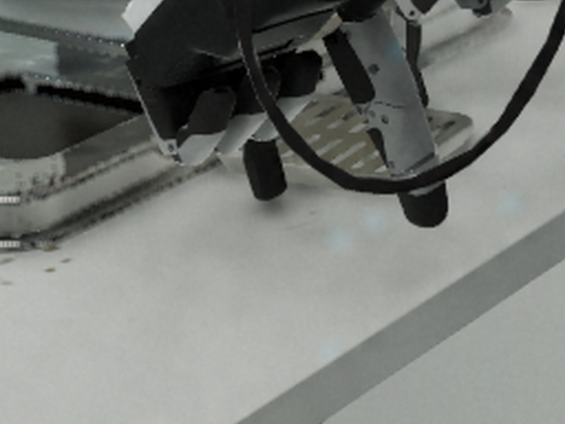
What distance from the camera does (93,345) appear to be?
1.357 metres

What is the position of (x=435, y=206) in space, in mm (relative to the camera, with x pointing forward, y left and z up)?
(1412, -67, 2)

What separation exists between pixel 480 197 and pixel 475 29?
0.241 meters

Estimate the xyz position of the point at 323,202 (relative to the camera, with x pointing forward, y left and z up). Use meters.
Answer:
(1.508, -0.019, 0.005)

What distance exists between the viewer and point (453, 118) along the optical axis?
62.27 inches

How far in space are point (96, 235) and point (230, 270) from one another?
7.9 cm

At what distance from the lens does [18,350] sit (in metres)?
1.356

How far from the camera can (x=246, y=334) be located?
1362 millimetres

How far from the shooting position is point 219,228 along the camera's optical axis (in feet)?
4.857

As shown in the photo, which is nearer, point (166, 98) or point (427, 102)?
point (166, 98)

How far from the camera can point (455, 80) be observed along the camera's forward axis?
1668 mm

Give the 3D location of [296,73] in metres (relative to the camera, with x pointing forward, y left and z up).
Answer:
(1.405, -0.006, 0.060)

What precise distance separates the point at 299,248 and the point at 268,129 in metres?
0.057

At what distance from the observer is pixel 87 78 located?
5.308ft

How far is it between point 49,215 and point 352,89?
0.531 feet

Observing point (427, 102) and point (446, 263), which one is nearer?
point (446, 263)

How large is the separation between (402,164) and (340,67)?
0.050 metres

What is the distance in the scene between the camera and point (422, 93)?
63.60 inches

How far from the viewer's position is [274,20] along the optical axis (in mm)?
1351

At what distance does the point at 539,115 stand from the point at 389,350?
10.82 inches
